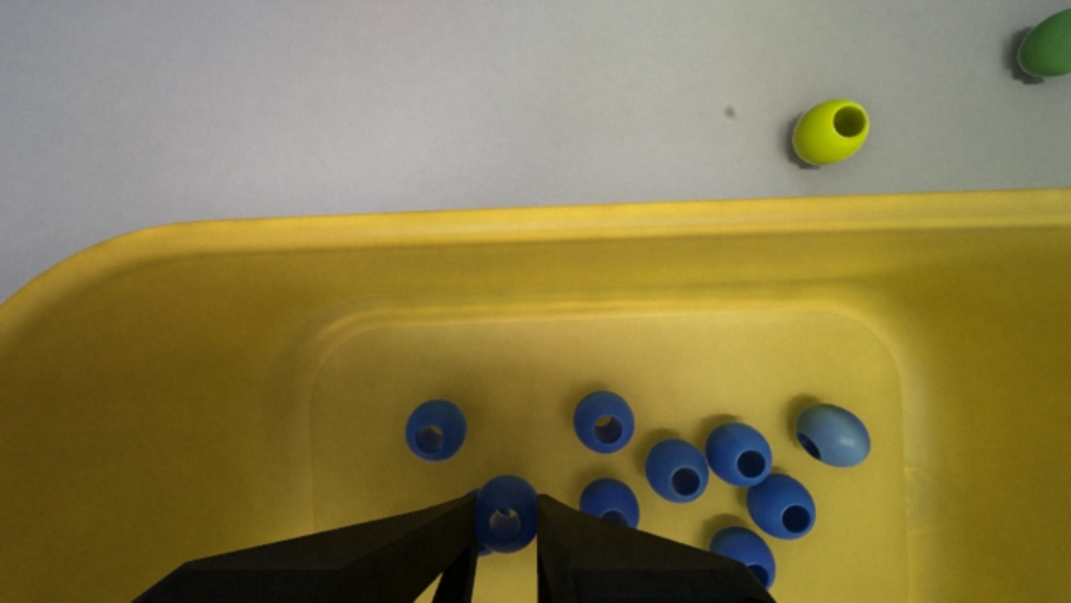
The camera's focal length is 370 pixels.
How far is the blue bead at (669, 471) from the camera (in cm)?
10.4
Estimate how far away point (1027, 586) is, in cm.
10.2
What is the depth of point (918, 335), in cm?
11.9
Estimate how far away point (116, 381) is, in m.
0.07
